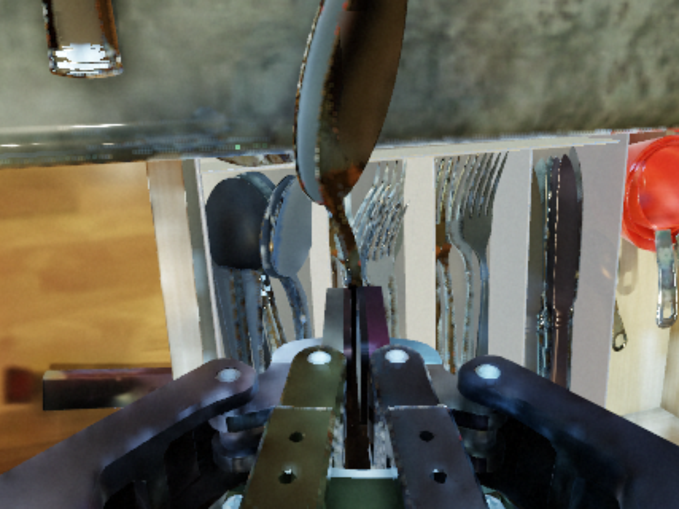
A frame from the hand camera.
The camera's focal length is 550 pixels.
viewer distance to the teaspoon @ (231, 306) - 342 mm
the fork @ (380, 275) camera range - 376 mm
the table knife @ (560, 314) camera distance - 420 mm
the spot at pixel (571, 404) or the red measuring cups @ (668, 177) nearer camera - The spot at pixel (571, 404)
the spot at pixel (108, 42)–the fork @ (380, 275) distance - 243 mm
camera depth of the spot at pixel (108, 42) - 171 mm
